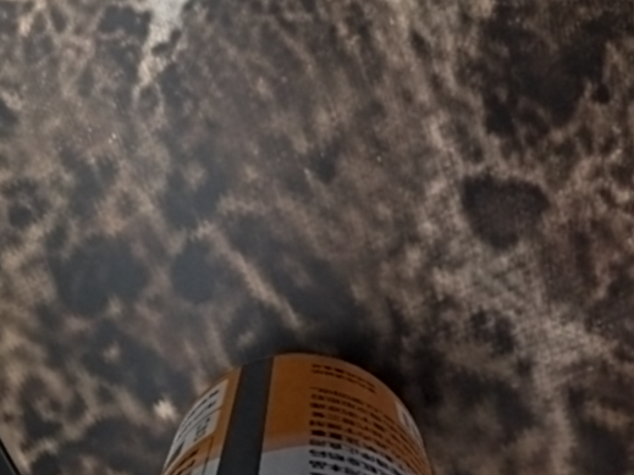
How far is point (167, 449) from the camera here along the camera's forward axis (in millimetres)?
195

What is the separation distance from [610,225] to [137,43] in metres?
0.104

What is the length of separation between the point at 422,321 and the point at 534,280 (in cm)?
2.5

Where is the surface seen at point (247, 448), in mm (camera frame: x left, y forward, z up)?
(11, 124, -32)

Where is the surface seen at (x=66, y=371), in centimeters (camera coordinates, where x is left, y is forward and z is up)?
(5.9, 19.2, -3.2)

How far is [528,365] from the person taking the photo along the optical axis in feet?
0.596

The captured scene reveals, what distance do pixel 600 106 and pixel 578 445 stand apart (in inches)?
2.96

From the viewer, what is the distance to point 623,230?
0.566ft

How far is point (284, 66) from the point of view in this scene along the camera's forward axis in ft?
0.559

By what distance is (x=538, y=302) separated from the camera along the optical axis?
0.584 ft

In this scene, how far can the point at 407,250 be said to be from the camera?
178mm

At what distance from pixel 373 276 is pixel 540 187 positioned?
1.55 inches

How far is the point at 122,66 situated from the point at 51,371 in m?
0.073

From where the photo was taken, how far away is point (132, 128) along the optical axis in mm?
176

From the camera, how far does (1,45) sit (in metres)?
0.174

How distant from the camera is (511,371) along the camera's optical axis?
182 mm

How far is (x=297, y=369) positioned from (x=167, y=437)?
55 millimetres

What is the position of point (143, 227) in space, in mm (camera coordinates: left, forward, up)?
(38, 181, 2)
